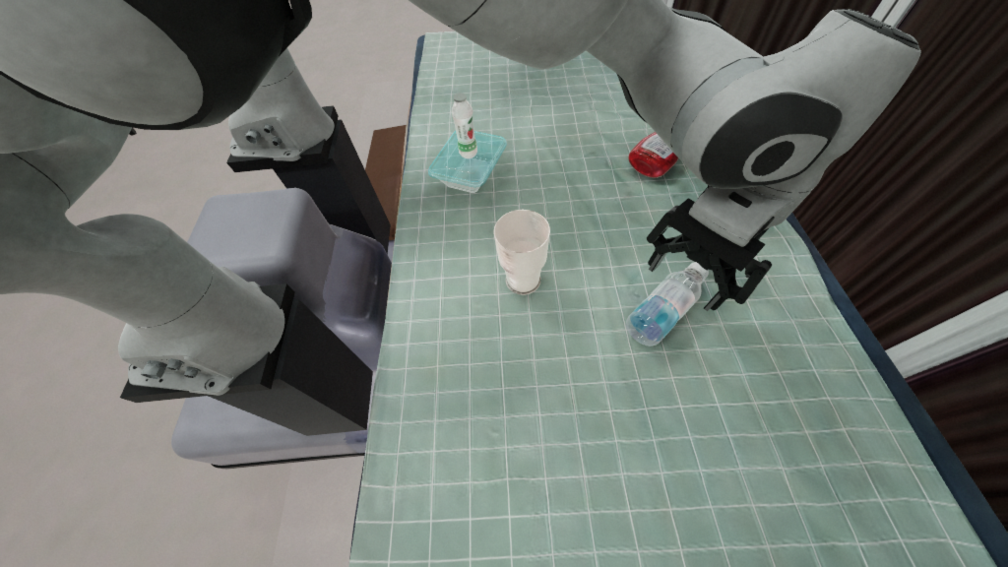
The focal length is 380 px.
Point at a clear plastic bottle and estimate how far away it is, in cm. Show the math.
Position in the image: (670, 298)
Edge pixels: (634, 338), (698, 272)
Apparent size = √((698 − 634)² + (338 − 272)²) = 92 px
Real size ≈ 14.1 cm
Distance = focal length × real size / apparent size = 380 × 14.1 / 92 = 58.2 cm
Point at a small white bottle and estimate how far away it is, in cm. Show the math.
Position in the image: (462, 129)
Edge pixels: (459, 93), (468, 158)
Apparent size = √((468 − 459)² + (158 − 93)²) = 66 px
Real size ≈ 11.6 cm
Distance = focal length × real size / apparent size = 380 × 11.6 / 66 = 66.8 cm
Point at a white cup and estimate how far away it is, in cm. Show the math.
Position in the image: (516, 257)
Edge pixels: (497, 252), (547, 252)
Apparent size = 547 − 497 = 50 px
Real size ≈ 7.1 cm
Distance = focal length × real size / apparent size = 380 × 7.1 / 50 = 54.0 cm
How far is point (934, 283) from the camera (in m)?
0.71
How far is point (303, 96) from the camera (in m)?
0.78
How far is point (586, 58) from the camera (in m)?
1.00
